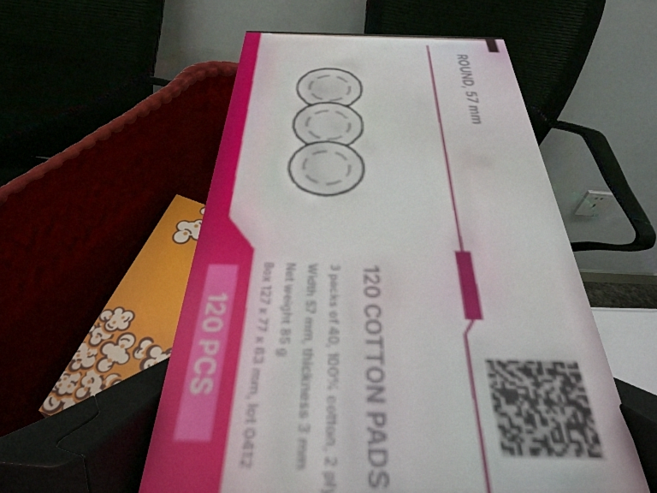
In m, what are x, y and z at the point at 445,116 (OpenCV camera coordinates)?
(0.029, -0.033, 0.114)

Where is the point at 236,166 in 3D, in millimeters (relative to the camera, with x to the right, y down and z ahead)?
(-21, -18, 103)

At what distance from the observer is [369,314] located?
8.3 centimetres

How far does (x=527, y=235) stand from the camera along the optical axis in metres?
0.094

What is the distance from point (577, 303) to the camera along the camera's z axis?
0.085 meters

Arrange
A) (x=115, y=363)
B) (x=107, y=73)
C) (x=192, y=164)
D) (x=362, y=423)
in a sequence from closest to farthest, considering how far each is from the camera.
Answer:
(x=362, y=423) → (x=115, y=363) → (x=192, y=164) → (x=107, y=73)

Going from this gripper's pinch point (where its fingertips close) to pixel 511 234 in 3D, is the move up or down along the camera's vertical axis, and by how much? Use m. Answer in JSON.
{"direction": "up", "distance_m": 0.031}

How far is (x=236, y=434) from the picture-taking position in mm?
71

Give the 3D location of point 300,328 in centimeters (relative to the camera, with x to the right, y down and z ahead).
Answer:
(-0.5, 1.5, 8.1)

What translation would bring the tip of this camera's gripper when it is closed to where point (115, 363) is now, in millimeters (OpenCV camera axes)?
(-136, 42, 163)

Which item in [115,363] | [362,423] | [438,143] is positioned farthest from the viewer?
[115,363]

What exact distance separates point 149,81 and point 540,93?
0.725 meters

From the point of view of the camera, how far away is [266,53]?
0.128 meters

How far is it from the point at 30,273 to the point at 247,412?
235 mm

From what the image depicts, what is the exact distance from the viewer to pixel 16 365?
257mm

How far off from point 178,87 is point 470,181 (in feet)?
0.955

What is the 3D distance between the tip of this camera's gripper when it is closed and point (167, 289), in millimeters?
228

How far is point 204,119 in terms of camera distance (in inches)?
14.82

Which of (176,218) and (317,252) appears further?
(176,218)

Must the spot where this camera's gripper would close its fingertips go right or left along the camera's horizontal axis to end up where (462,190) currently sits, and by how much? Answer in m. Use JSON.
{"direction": "right", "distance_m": 0.021}

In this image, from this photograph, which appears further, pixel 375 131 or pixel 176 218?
pixel 176 218

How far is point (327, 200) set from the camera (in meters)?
0.098

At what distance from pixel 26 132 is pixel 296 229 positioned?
0.948 metres

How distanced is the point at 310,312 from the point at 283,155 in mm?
41

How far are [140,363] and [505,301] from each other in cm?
24.6

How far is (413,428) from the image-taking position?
0.236ft

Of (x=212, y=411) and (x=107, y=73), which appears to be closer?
(x=212, y=411)
